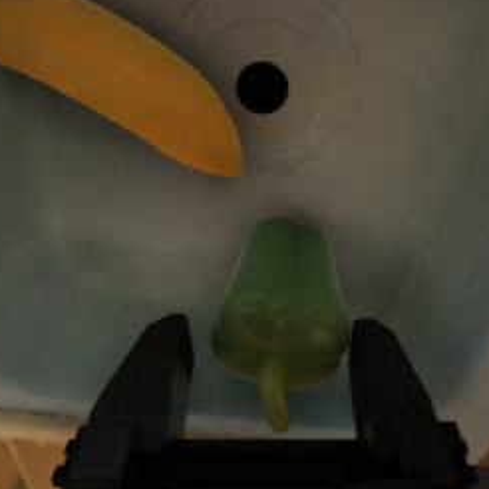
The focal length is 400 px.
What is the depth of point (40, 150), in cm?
14.8
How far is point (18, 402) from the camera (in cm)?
14.2
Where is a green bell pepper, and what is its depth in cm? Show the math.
Position in the image: (295, 344)
Edges: (221, 299), (347, 349)
Apparent size = sqrt((347 - 221)**2 + (349 - 299)**2) = 136 px
True size ~ 4.2 cm
Depth = focal length * true size / apparent size = 400 * 4.2 / 136 = 12.4 cm
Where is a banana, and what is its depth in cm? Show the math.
Position in the image: (86, 70)
Edges: (91, 106), (135, 26)
Apparent size = sqrt((135 - 91)**2 + (106 - 26)**2) = 91 px
True size ~ 2.5 cm
Depth = focal length * true size / apparent size = 400 * 2.5 / 91 = 11.0 cm
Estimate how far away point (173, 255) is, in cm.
17.6
